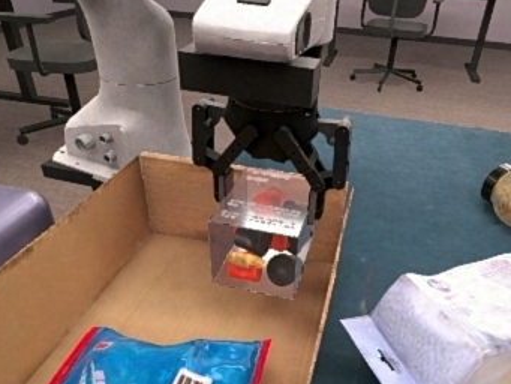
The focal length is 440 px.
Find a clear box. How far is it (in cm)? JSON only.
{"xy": [267, 231], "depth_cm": 37.8}
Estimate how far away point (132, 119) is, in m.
0.623
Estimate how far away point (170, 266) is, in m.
0.523
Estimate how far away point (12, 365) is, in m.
0.366
